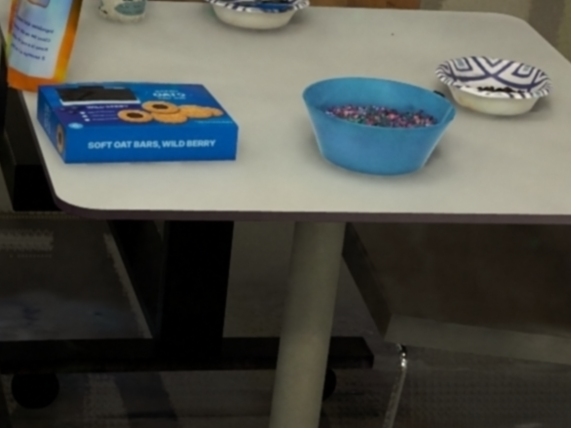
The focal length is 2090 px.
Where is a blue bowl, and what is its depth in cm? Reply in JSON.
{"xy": [345, 139], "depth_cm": 232.9}
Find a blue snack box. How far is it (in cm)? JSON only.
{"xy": [157, 126], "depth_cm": 231.2}
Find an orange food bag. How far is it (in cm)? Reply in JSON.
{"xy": [35, 4], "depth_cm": 249.0}
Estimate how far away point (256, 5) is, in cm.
280.2
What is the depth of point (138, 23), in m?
2.803
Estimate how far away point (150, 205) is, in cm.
220.4
